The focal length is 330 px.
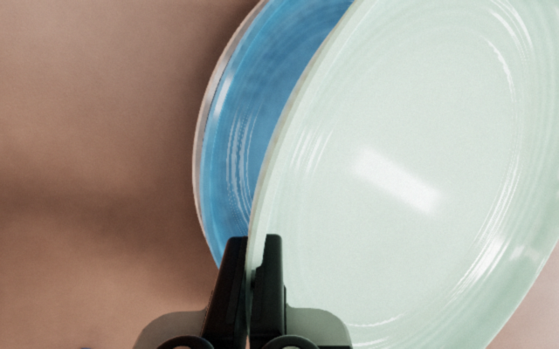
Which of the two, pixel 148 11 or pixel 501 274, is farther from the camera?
pixel 501 274

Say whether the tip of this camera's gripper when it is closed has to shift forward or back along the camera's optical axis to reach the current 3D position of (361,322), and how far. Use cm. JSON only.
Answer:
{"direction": "forward", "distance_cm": 5.5}

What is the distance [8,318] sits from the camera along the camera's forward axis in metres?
0.145

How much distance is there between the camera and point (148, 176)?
0.516 feet

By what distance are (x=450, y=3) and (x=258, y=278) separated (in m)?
0.114

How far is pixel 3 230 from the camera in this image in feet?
0.438

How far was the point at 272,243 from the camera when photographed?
0.087 m

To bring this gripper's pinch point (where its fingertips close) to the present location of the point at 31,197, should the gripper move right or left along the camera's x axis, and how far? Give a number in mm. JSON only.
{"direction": "left", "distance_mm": 95}

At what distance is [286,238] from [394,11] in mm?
80

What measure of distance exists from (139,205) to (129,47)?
7.2cm

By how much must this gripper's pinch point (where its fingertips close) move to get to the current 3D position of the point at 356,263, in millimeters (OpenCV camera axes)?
(40, 11, 39)

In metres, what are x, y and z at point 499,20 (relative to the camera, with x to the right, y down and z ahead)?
(0.089, -0.063, 0.133)

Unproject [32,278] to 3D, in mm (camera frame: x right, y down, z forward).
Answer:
(-109, 46, 145)

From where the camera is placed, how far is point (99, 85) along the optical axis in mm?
136

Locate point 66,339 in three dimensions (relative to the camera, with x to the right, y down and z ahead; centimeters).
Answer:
(-10.5, 8.1, 16.1)

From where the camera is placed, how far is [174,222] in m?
0.172

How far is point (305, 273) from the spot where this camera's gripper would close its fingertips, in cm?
3.2

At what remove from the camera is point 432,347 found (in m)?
0.176

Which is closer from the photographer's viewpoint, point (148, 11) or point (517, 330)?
point (148, 11)

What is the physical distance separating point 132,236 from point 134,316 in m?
0.048

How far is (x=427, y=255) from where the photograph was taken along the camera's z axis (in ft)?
0.541

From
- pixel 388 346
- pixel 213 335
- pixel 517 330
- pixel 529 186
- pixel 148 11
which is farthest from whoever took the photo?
pixel 517 330

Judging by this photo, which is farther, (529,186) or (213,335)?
(529,186)

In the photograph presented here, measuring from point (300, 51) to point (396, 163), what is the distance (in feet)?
0.236

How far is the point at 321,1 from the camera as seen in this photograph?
15.1cm

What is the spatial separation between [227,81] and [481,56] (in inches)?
4.21

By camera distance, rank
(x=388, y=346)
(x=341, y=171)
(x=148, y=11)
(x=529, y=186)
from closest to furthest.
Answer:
(x=341, y=171) → (x=148, y=11) → (x=388, y=346) → (x=529, y=186)
